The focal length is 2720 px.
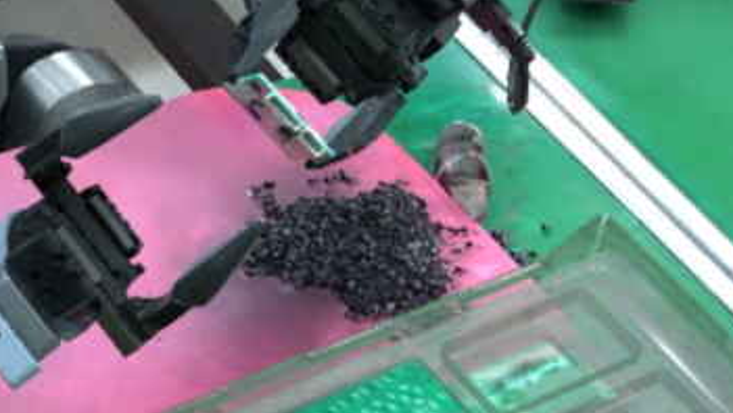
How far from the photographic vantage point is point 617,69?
172.3cm

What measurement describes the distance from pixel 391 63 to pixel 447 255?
30.3 cm

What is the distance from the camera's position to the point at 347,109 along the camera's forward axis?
1.63m

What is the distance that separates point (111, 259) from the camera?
1247 millimetres

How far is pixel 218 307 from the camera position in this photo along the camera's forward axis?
1483 millimetres

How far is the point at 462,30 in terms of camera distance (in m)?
1.71

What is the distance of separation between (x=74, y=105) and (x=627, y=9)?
364 mm

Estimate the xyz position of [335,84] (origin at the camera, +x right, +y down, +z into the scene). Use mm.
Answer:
(-15, -57, 1275)

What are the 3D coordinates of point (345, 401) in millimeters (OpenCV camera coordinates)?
(-10, 98, 1364)

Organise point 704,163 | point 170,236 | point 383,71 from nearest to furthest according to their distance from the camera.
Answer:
point 383,71 < point 170,236 < point 704,163

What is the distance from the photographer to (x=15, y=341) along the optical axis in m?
1.17

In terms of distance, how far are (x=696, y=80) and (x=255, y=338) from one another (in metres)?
0.40

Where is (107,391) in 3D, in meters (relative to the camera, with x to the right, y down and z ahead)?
(-0.135, 0.096, 1.422)

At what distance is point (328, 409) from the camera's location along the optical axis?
1357 mm

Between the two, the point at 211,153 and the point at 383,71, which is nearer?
the point at 383,71

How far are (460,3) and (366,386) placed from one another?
0.24 metres

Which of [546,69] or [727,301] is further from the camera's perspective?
[546,69]

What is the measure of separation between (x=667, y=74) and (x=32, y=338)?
2.176 feet

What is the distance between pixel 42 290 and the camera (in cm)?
122.2

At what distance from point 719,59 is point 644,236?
19.6 centimetres

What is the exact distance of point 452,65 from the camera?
5.549ft

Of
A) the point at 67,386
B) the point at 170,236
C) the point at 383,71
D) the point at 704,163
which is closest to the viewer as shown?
the point at 383,71
